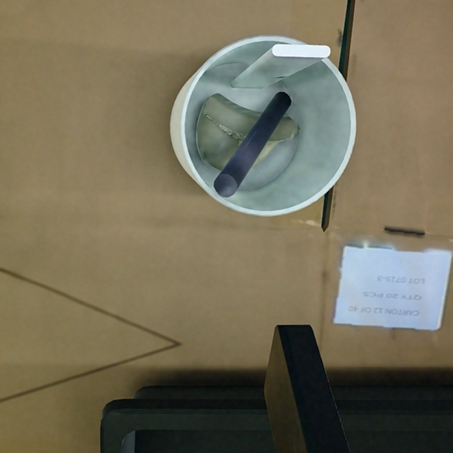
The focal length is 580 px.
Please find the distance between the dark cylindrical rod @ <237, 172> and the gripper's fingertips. About 0.164 m
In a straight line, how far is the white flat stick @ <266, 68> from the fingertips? About 0.154 m
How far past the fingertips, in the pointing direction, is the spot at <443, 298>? About 0.189 m
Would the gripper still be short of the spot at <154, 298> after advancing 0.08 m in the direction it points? Yep
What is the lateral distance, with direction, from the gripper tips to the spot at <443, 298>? Right: 0.197 m
